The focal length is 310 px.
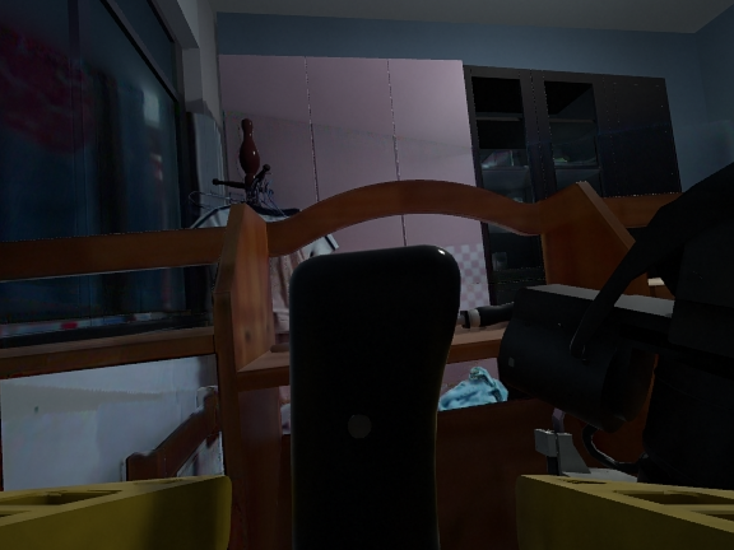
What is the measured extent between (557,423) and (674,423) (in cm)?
10.7

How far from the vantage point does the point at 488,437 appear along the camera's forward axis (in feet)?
1.113

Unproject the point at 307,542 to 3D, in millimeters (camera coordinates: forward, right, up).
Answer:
(54, -10, -46)

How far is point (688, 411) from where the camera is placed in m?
0.115

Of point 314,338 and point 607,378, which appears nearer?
point 314,338

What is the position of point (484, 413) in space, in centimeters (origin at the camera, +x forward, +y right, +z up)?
(35.7, 14.2, -16.3)

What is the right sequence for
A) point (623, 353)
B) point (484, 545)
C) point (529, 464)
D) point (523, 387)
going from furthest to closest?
point (529, 464) > point (484, 545) > point (523, 387) > point (623, 353)

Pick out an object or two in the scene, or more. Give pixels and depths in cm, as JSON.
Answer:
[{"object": "black handled knife", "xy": [384, 424], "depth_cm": 5.3}]

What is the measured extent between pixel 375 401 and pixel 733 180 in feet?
0.471

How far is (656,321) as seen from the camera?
0.405 ft

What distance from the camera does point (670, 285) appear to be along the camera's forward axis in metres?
0.114

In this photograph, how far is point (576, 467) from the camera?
0.203 meters

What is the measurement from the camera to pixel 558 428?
0.700 ft

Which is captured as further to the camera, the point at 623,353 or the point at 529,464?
the point at 529,464

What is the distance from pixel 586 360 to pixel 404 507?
0.138 metres

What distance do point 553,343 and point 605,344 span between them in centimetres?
2.4

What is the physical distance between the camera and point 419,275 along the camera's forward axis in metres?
0.054

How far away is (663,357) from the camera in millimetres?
130
